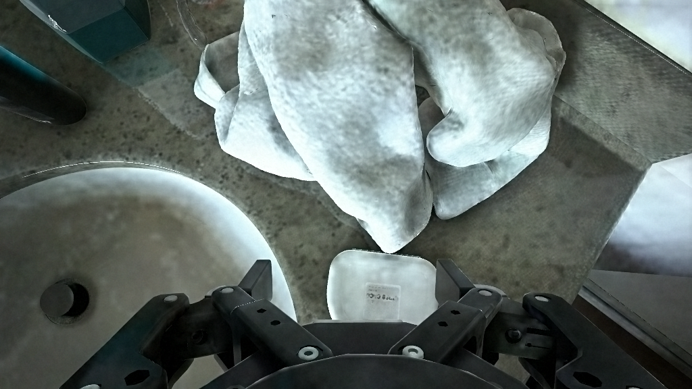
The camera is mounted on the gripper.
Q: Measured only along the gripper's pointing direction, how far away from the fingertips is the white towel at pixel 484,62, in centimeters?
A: 1.5 centimeters
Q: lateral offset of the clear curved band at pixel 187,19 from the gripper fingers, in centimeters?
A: 13.5 centimeters left
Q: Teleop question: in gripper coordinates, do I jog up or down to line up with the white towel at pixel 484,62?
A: up
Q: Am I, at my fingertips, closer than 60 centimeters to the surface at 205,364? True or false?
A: true
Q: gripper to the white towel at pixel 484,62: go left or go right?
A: right
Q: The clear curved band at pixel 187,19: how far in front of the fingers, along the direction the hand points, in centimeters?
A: 11.9 centimeters
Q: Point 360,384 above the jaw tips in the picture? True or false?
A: false
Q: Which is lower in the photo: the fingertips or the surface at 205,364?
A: the surface at 205,364
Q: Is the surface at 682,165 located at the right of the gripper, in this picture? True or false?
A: true
